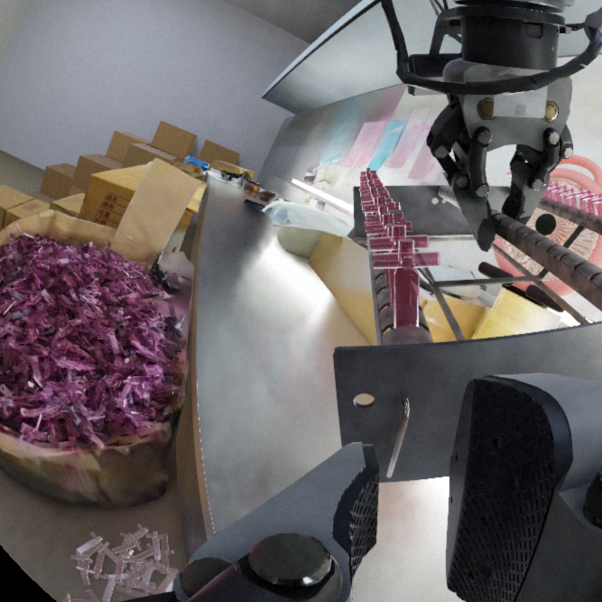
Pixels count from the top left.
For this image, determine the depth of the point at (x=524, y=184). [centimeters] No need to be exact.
16 cm
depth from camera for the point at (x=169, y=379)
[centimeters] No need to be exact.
31 cm
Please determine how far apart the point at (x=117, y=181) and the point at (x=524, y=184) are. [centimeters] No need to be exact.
93 cm
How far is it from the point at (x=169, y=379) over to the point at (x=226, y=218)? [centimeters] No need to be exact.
83 cm
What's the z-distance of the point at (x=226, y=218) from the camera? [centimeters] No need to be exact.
105 cm
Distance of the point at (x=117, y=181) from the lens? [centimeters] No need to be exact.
78 cm
